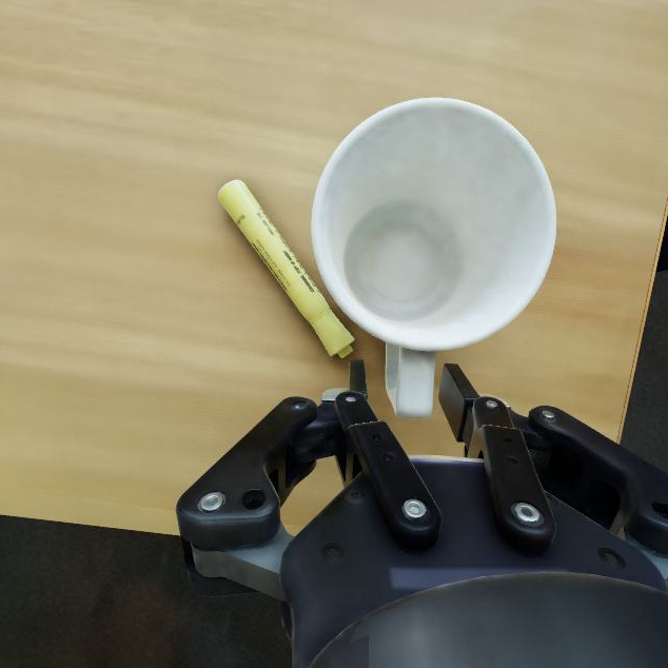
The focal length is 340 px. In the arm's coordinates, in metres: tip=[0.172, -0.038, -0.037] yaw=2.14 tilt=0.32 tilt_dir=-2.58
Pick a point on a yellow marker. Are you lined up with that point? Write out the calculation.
Yellow marker: pixel (307, 299)
Spot straight below the gripper: (395, 373)
Gap right in the image ≈ -0.053 m
Gap up in the image ≈ 0.040 m
Image right, in the arm's axes = (cos(yaw), sin(yaw)) = (cos(2.14), sin(2.14)) = (-0.539, 0.842)
Image up, in the arm's axes = (-sin(yaw), cos(yaw)) = (-0.842, -0.539)
Move = gap right * image right + gap up * image up = -0.053 * (-0.539, 0.842) + 0.040 * (-0.842, -0.539) = (-0.005, -0.066) m
Target = tip + move = (0.172, -0.038) + (-0.005, -0.066) = (0.167, -0.104) m
Distance to move = sqrt((-0.005)^2 + (-0.066)^2) = 0.066 m
Lined up (within 0.02 m)? 0.066 >= 0.02, so no
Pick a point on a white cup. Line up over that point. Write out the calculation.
White cup: pixel (404, 256)
Spot straight below the gripper: (395, 373)
Gap right in the image ≈ 0.005 m
Gap up in the image ≈ 0.071 m
Image right, in the arm's axes = (cos(yaw), sin(yaw)) = (cos(2.14), sin(2.14)) = (-0.539, 0.842)
Image up, in the arm's axes = (-sin(yaw), cos(yaw)) = (-0.842, -0.539)
Move = gap right * image right + gap up * image up = 0.005 * (-0.539, 0.842) + 0.071 * (-0.842, -0.539) = (-0.062, -0.034) m
Target = tip + move = (0.172, -0.038) + (-0.062, -0.034) = (0.110, -0.072) m
Distance to move = sqrt((-0.062)^2 + (-0.034)^2) = 0.071 m
Already lined up (within 0.02 m)? 0.071 >= 0.02, so no
